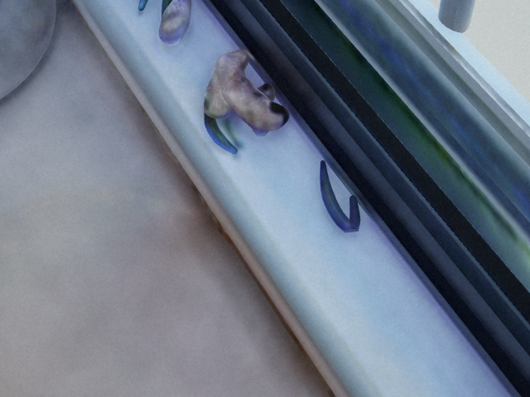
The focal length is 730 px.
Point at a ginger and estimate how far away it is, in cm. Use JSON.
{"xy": [256, 102], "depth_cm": 45.0}
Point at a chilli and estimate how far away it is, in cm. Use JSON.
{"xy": [217, 134], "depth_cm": 46.7}
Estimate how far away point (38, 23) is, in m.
0.58
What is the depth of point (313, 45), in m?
0.41
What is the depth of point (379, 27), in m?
0.43
